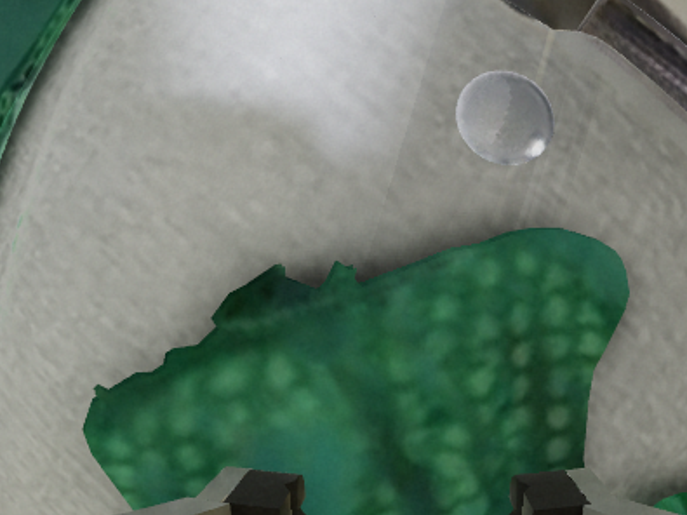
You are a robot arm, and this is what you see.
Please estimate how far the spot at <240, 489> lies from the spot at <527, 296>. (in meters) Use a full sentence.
The real-world distance between the spot at <240, 489> and the spot at <527, 296> is approximately 0.077 meters.
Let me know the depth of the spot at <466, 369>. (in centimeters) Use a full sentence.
The spot at <466, 369> lies at roughly 10.3 centimeters from the camera.
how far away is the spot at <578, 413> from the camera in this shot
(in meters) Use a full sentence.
The spot at <578, 413> has a depth from the camera of 0.107 meters.
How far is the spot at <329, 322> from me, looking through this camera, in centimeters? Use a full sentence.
The distance from the camera to the spot at <329, 322> is 10.0 centimeters.
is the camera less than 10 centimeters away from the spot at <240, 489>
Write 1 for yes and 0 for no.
1
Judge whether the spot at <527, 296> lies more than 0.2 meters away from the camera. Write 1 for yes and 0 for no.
0
